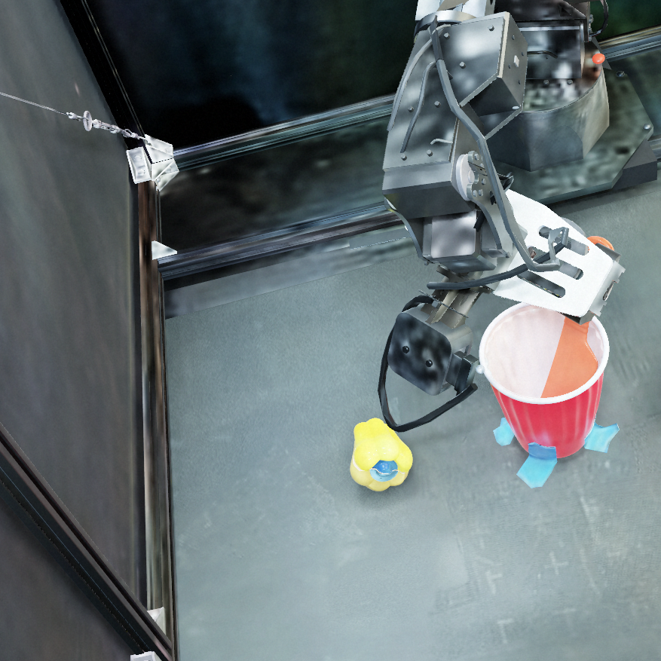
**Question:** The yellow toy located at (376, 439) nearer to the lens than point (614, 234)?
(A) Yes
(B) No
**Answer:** (A)

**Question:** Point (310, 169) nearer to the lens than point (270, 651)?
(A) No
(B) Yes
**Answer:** (A)

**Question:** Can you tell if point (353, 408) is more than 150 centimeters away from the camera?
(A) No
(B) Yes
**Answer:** (A)

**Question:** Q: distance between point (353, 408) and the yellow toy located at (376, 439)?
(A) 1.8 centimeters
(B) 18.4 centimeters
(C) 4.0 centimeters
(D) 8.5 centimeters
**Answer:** (D)

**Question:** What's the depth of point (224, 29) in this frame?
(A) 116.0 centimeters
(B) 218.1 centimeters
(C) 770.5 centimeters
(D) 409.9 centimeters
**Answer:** (A)

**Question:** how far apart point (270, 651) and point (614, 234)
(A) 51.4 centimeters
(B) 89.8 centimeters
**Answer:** (A)

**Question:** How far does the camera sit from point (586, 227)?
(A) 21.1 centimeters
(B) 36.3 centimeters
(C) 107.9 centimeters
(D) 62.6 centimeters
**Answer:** (C)

